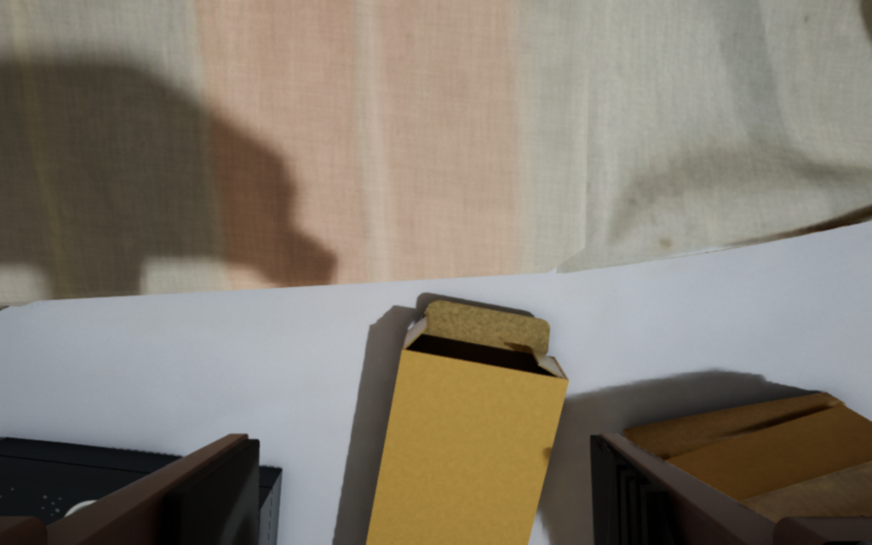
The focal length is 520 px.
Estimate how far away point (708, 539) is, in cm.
6.9
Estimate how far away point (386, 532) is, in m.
0.327
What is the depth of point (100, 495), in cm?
31.7
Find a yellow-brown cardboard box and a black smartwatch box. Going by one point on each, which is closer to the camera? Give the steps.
Yellow-brown cardboard box: at (444, 466), depth ≈ 31.8 cm
Black smartwatch box: at (148, 459), depth ≈ 35.4 cm
Comparison: 31.8 < 35.4
Answer: yellow-brown cardboard box
